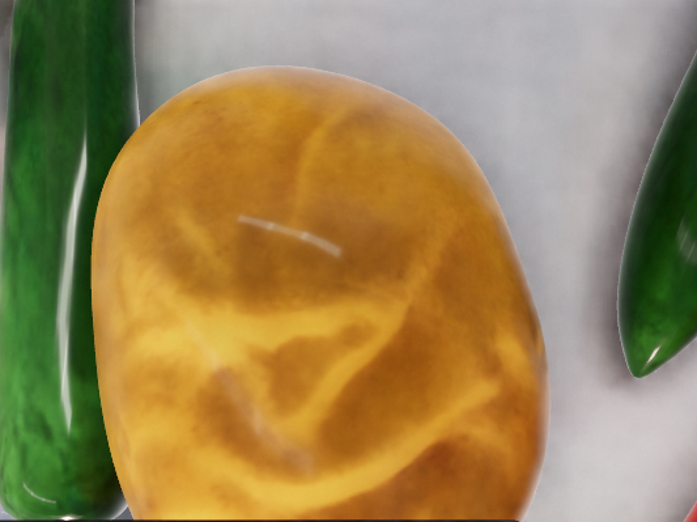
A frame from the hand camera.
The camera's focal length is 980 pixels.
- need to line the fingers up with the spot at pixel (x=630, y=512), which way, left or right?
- right
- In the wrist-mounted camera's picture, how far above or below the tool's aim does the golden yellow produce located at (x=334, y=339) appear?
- 1.1 cm up
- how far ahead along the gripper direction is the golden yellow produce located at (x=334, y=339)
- 1.4 cm
